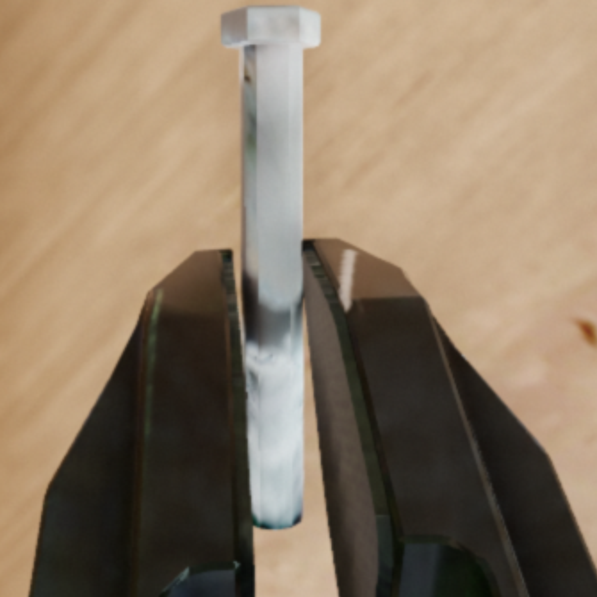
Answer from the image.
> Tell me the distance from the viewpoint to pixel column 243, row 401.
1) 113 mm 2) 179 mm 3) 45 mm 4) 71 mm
4
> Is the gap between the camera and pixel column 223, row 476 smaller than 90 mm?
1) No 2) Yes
2
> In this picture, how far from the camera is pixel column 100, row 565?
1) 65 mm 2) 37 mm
1
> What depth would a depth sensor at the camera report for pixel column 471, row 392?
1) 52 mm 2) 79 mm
2
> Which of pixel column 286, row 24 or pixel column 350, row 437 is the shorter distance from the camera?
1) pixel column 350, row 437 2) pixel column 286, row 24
1
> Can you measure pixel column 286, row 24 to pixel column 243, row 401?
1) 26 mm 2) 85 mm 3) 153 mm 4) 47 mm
4
